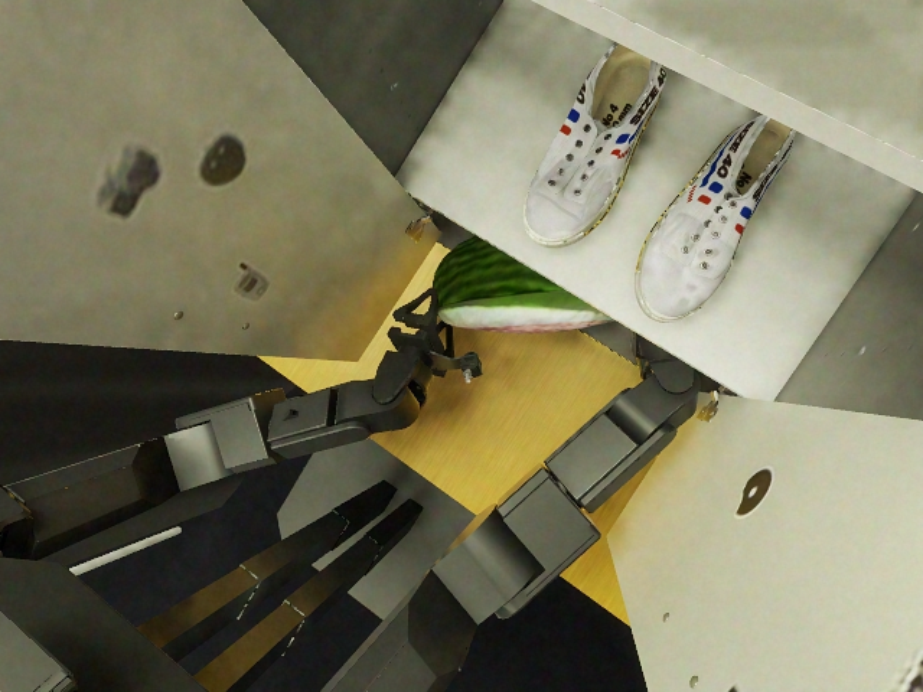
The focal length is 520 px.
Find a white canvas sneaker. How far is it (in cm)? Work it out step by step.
Pixel: (682, 267)
Edges: (675, 199), (742, 234)
Span in pixels = sqrt((742 - 675)^2 + (234 - 199)^2) = 76 px
Actual span ≈ 8.2 cm
Distance from the camera = focal length * actual span / span in pixels = 520 * 8.2 / 76 = 56.1 cm
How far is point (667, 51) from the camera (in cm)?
18.0
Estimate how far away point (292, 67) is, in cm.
39.4
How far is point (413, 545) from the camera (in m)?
1.494
